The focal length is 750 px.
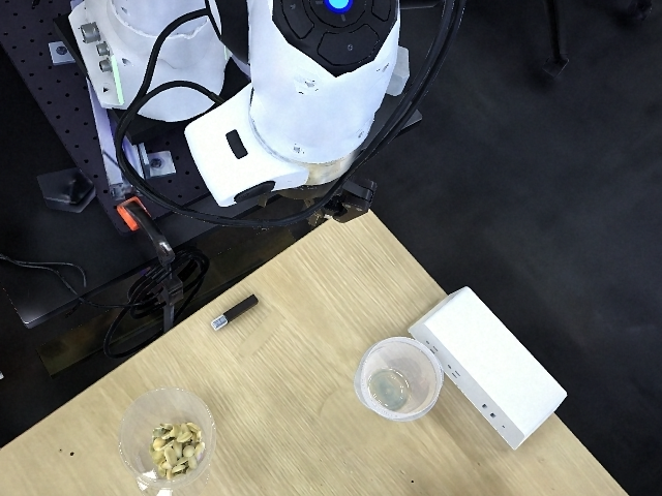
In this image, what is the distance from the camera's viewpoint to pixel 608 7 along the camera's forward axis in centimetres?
225.9

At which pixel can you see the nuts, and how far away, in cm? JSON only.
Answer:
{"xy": [192, 454], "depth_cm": 69.7}

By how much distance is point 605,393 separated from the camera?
5.707 ft

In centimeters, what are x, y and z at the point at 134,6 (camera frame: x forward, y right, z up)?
(78.3, -20.4, 25.1)

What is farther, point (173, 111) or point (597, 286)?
point (597, 286)

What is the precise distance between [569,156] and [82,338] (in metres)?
1.305

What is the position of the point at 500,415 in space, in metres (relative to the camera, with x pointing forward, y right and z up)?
(0.853, 0.191, -0.190)

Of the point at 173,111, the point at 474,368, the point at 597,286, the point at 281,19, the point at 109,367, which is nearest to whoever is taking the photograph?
the point at 281,19

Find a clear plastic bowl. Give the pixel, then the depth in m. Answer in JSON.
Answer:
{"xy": [412, 390], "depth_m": 0.885}

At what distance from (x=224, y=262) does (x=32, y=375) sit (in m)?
0.460

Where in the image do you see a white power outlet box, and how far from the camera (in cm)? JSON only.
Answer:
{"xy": [472, 328], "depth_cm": 87.3}

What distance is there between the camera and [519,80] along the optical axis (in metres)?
2.087

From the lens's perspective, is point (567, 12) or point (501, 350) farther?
point (567, 12)

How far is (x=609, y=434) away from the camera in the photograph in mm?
1699

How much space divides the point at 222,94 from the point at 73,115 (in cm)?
20.1

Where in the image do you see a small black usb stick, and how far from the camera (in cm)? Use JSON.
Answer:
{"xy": [217, 324], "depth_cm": 87.3}

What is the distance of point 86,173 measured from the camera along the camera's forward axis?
0.952 metres

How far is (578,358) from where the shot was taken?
1.765 meters

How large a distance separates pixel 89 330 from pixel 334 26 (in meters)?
1.300

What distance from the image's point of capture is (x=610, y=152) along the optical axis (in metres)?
2.033

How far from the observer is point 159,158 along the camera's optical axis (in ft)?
3.188
